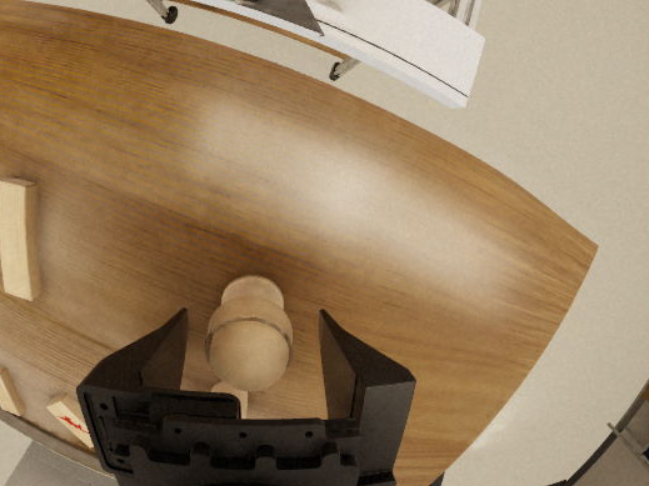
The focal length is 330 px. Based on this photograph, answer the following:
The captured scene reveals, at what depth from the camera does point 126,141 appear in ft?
0.561

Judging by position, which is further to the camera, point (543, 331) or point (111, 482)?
point (111, 482)

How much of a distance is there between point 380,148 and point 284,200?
6.8cm

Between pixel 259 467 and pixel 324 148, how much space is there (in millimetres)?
167

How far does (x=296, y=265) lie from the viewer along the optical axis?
0.706 ft

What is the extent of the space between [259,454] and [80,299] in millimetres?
196

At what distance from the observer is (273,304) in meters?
0.179

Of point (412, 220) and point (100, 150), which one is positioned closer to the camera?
point (100, 150)

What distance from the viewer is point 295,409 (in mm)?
259

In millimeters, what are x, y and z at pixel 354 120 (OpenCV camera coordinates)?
(20, -73, 192)

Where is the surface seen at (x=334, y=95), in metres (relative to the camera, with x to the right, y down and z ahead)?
(0.008, -0.087, 0.185)

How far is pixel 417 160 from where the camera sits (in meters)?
0.207

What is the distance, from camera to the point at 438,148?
20.6 cm

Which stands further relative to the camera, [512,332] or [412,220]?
[512,332]

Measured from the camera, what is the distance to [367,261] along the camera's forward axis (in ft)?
0.731

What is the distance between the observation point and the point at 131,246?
0.632ft

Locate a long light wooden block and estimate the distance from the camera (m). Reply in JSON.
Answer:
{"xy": [20, 236], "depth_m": 0.161}

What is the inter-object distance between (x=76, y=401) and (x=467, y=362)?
14.17 inches

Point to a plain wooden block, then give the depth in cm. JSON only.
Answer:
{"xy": [9, 396], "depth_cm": 20.3}
